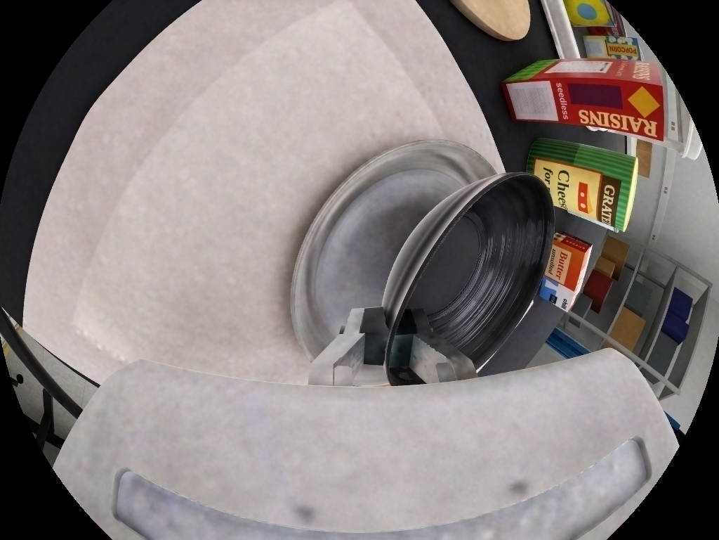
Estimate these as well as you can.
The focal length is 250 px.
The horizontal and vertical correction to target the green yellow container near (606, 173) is 17.2 centimetres right and 8.4 centimetres up.
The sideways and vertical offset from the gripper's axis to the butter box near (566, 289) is 26.2 centimetres right and 6.9 centimetres down.
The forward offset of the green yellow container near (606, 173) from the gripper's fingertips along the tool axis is 4.5 centimetres.
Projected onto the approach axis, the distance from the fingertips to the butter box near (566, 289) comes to 12.4 centimetres.
